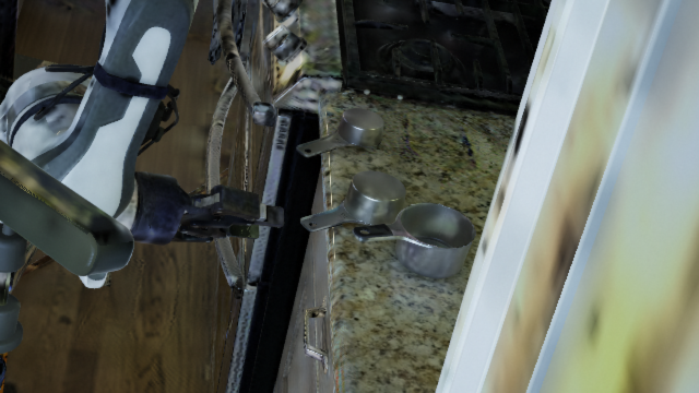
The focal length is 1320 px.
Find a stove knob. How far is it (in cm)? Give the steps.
Position in the image: (286, 46)
Opposite edges: (271, 52), (292, 31)
Size in pixels = sqrt((292 - 271)^2 + (52 - 31)^2) = 30 px
Actual size: about 4.0 cm
Depth = focal length * actual size / size in pixels = 1320 * 4.0 / 30 = 176.0 cm
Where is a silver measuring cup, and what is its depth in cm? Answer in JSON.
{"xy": [378, 207], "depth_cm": 151.2}
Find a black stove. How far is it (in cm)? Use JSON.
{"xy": [434, 92], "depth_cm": 179.3}
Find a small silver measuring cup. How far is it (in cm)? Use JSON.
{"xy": [368, 130], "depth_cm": 165.4}
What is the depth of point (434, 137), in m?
1.73
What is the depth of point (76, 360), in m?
2.58
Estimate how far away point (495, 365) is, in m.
0.88
